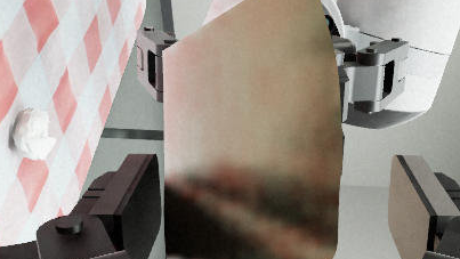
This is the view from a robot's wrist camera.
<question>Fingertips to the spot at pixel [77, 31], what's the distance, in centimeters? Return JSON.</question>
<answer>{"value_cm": 38.6}</answer>
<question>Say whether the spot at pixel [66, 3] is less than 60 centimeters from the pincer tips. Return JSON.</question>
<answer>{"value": true}</answer>
